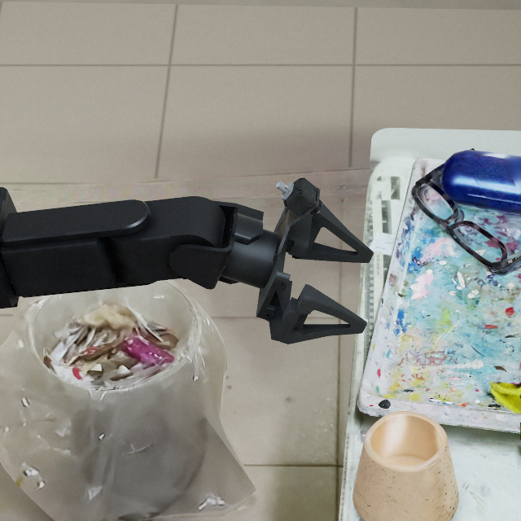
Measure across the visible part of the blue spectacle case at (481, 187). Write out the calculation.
Actual span ~ 6.2 cm
Opposite edges: (478, 209), (487, 151)
Span in pixels = sqrt((487 - 478)**2 + (209 - 151)**2) = 59 px
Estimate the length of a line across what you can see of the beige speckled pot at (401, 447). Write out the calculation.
Actual span ~ 8.9 cm
Opposite edges: (358, 466), (453, 466)
Span in pixels = 453 - 358 = 95 px
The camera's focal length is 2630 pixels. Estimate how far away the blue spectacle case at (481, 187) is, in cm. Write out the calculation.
Depth = focal length * actual span / span in pixels = 2630 * 6.2 / 59 = 276.4 cm
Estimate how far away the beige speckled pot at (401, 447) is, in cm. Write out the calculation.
Depth = focal length * actual span / span in pixels = 2630 * 8.9 / 95 = 246.4 cm
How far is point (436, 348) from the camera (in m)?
2.658
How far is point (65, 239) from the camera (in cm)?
256.7
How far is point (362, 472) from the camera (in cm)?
248.2
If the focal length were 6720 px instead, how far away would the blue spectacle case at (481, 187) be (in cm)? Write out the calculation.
Depth = focal length * actual span / span in pixels = 6720 * 6.2 / 59 = 706.2 cm
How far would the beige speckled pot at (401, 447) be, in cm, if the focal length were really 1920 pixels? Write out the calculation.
Depth = focal length * actual span / span in pixels = 1920 * 8.9 / 95 = 179.9 cm
